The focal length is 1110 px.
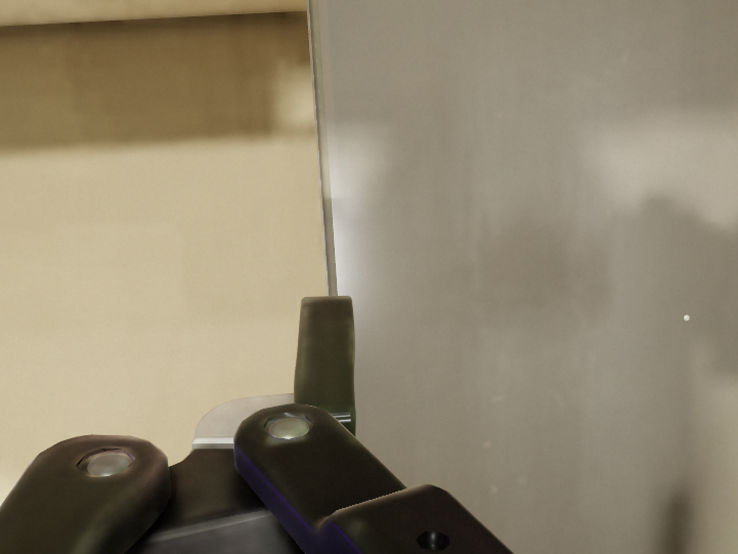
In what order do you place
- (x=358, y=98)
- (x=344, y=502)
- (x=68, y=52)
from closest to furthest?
(x=344, y=502) → (x=358, y=98) → (x=68, y=52)

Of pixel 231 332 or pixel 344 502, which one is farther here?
pixel 231 332

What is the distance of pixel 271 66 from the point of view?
1.353ft

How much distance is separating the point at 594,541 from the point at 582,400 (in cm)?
3.4

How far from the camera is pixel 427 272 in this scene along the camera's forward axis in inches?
9.93

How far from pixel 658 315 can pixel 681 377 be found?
1.6 centimetres

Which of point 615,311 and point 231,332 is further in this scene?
point 231,332

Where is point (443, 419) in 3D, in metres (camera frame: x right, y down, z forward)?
(0.017, 0.033, 0.256)

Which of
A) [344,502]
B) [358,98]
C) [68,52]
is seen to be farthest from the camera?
[68,52]

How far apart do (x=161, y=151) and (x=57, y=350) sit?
0.084m

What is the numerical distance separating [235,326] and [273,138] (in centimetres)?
7.2

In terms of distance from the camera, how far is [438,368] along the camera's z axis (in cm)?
25.5

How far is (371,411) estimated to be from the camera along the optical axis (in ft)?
0.837

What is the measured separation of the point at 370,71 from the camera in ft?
0.807

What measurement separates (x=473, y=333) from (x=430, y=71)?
60 millimetres

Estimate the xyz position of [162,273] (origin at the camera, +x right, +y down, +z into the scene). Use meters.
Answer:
(-0.077, -0.001, 0.419)

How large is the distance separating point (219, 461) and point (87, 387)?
0.312m

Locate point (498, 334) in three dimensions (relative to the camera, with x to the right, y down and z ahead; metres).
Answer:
(0.030, 0.013, 0.255)

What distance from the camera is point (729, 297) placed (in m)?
0.257

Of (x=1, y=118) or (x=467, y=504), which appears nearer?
(x=467, y=504)

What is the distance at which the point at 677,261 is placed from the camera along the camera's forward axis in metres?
0.255

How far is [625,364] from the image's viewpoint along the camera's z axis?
0.258 metres

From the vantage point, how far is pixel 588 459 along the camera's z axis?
0.852 ft
